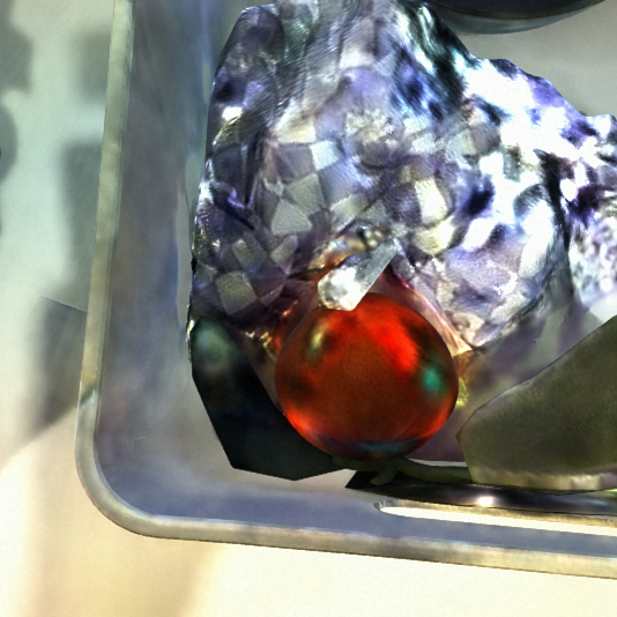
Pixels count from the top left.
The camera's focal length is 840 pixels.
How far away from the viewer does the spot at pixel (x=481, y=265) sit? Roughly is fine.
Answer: 0.33 m
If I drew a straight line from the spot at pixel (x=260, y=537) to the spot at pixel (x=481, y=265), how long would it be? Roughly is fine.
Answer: 0.14 m
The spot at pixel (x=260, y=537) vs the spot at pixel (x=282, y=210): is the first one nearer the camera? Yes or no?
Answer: yes
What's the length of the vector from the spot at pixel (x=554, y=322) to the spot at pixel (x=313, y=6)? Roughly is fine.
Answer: 0.18 m
